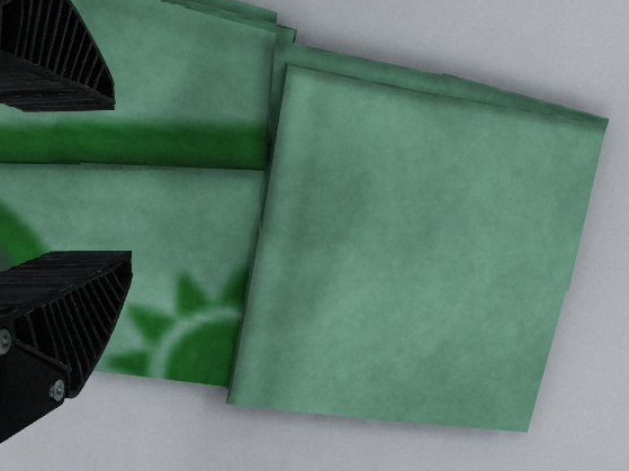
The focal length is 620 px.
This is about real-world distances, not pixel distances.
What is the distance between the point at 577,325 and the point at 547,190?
82mm

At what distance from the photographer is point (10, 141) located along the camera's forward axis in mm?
245

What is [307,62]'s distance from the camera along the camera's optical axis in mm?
258

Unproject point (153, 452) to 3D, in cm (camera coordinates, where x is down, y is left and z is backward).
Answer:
(10.3, 7.5, -29.5)

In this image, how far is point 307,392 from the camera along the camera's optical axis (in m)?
0.281

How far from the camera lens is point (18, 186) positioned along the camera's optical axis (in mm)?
253

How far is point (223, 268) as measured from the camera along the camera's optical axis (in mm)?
270

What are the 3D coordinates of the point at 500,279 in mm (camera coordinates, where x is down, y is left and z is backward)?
(21, -86, -282)

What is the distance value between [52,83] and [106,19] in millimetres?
98

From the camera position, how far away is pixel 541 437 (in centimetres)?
32.3

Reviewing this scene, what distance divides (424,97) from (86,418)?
8.18 inches

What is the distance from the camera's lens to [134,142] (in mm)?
249

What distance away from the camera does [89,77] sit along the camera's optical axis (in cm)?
17.0

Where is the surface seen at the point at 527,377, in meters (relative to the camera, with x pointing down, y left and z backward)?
(0.069, -0.104, -0.295)

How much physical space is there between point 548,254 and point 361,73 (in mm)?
119

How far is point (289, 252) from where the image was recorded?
0.266m
